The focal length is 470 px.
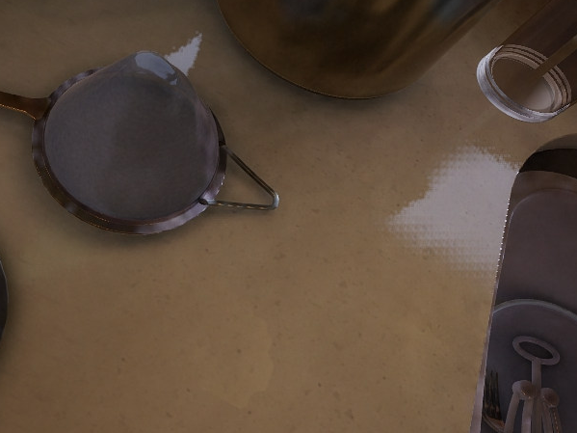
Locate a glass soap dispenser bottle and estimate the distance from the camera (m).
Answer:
(549, 67), 0.300 m

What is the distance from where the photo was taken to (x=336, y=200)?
26.7cm

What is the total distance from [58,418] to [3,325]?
0.144 feet

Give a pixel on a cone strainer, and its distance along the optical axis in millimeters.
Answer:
(130, 120), 182 millimeters

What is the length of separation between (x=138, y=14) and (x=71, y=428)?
0.750 feet

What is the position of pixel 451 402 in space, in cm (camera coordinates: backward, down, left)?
(-24.4, 8.8, -7.5)

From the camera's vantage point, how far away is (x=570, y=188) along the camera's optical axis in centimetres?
37.3

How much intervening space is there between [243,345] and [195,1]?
21.5 centimetres

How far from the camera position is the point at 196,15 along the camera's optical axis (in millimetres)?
287

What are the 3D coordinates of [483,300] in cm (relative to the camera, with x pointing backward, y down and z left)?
(-27.3, 4.4, -10.1)

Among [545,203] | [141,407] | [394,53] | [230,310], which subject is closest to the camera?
[141,407]

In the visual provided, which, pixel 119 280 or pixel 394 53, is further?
pixel 394 53

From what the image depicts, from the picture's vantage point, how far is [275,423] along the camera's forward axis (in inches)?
8.31

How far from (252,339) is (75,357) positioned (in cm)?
7.9

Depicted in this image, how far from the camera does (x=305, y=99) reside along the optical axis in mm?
289

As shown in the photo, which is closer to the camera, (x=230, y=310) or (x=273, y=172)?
(x=230, y=310)

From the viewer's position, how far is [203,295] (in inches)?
8.71

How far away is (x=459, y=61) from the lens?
1.138 feet

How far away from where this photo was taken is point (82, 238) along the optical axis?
211mm
